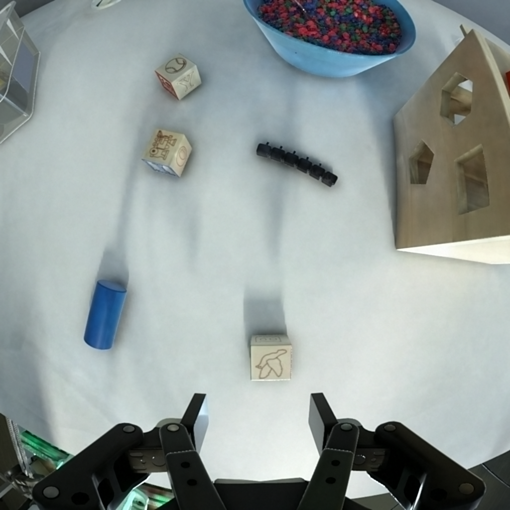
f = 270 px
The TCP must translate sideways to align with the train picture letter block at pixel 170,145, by 7.1 cm left.
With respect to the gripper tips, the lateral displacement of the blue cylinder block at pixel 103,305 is 12.7 cm left.
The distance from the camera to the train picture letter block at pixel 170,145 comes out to 19.6 cm.
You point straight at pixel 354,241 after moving 8.5 cm right and 10.5 cm up.
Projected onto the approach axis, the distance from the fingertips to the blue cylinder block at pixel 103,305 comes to 5.0 cm.
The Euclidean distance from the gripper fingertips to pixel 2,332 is 33.7 cm.
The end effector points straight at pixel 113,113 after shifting 15.5 cm left and 24.5 cm up.
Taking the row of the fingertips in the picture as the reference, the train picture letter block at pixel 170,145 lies above it.
